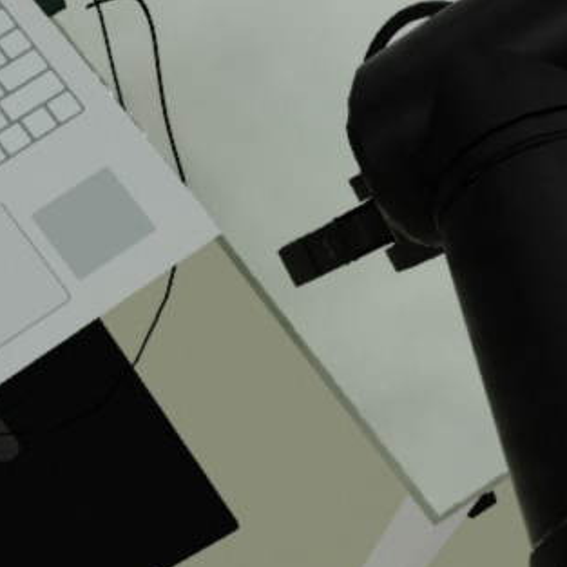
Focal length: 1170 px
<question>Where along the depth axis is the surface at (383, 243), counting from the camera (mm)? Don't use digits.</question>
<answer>Six hundred forty-seven millimetres.</answer>
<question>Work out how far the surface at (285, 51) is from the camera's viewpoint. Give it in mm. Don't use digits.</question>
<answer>Nine hundred seventy-seven millimetres.</answer>
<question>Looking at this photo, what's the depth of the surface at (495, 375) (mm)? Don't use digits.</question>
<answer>Three hundred sixty-three millimetres.</answer>
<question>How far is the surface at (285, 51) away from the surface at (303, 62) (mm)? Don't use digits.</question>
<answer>Nineteen millimetres.</answer>
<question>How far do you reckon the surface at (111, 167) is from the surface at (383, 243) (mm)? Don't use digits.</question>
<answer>One hundred eighty-nine millimetres.</answer>
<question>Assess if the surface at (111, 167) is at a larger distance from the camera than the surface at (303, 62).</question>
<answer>No.</answer>
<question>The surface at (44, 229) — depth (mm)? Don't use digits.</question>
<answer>Seven hundred twelve millimetres.</answer>
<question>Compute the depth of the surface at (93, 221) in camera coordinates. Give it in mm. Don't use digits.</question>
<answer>Seven hundred sixteen millimetres.</answer>
